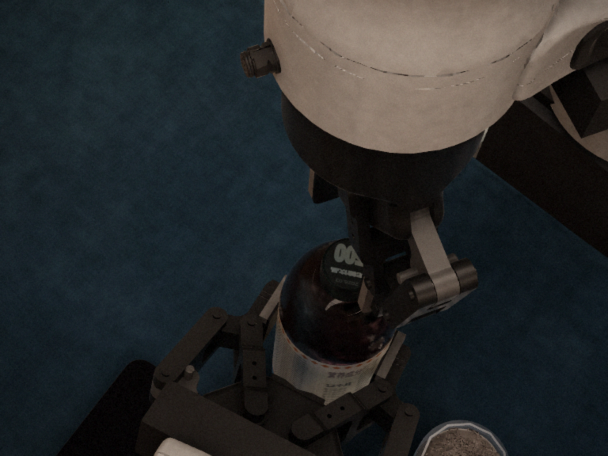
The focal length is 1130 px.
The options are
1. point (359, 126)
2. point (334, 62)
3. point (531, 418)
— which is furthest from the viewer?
point (531, 418)

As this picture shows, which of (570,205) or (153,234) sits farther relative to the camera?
(570,205)

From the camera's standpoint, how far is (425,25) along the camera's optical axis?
11.68 inches

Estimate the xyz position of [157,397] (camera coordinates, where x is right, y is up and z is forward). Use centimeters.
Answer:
(-6.3, -7.3, 48.9)

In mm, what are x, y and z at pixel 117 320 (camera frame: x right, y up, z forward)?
(-122, -60, 742)

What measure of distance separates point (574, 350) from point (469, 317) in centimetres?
7.2

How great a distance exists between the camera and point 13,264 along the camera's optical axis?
29.69 inches

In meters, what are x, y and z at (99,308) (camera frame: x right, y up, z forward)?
(-0.135, -0.053, 0.745)

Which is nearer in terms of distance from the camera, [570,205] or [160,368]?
[160,368]

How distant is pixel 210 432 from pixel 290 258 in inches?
11.53

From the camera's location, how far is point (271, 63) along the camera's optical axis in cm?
34.9

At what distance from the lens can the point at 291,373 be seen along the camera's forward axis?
63.7 centimetres

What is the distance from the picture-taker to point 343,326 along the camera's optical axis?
55.9 cm

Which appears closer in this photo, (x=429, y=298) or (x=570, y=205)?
(x=429, y=298)

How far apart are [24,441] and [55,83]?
25.8 cm

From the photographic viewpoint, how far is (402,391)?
73.4 cm

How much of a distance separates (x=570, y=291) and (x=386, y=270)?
334 mm

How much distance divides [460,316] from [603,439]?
0.396 feet

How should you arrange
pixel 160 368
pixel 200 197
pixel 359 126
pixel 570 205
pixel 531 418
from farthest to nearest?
pixel 570 205 > pixel 200 197 > pixel 531 418 > pixel 160 368 > pixel 359 126

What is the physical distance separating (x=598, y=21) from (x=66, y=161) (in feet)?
1.682

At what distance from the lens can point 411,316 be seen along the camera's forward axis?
1.412 feet

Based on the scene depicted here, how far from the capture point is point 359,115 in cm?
33.7

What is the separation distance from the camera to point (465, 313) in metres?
0.758
